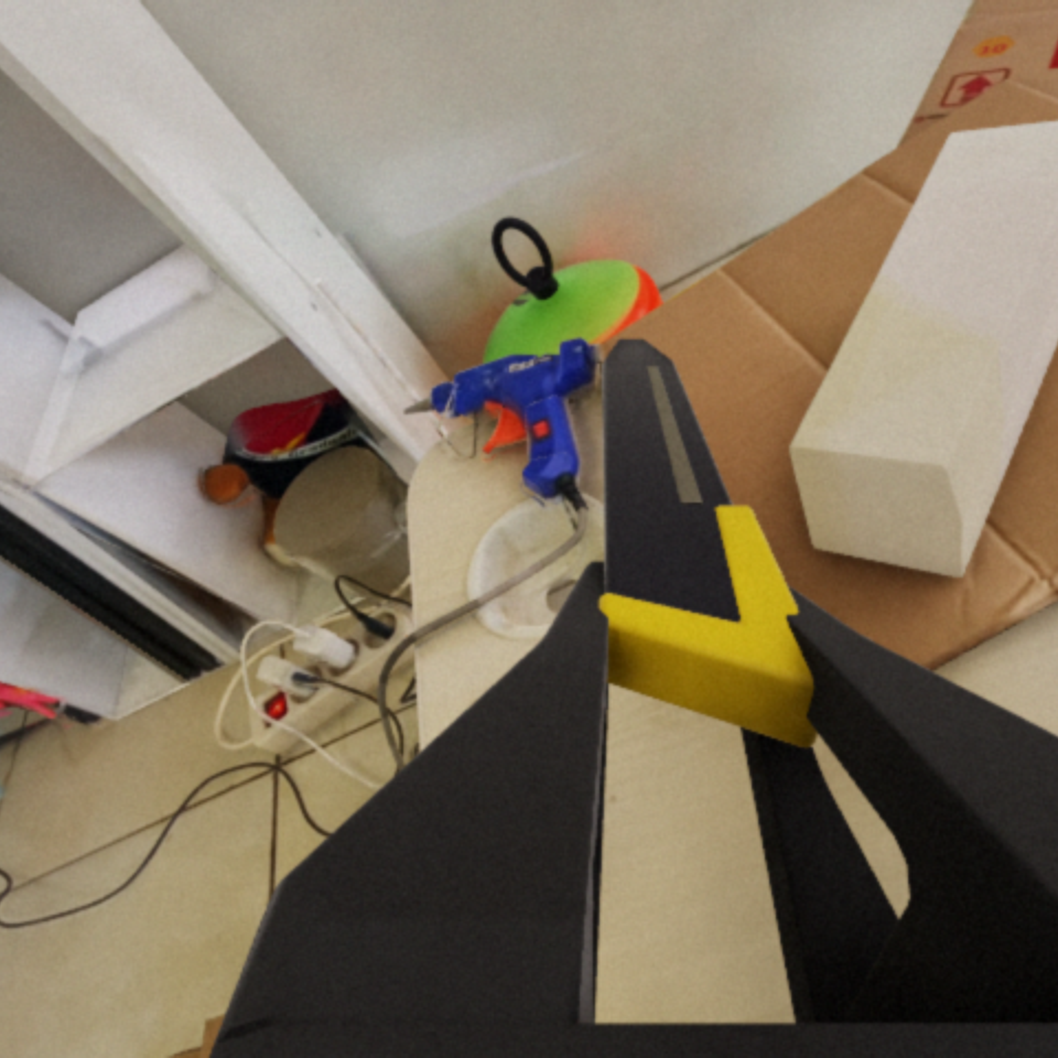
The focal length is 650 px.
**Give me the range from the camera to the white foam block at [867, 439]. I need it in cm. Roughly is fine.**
About 20 cm

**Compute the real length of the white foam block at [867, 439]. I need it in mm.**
About 166 mm

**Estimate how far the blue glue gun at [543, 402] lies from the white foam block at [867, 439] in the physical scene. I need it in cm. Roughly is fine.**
About 19 cm

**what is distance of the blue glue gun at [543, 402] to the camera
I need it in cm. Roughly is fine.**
About 35 cm

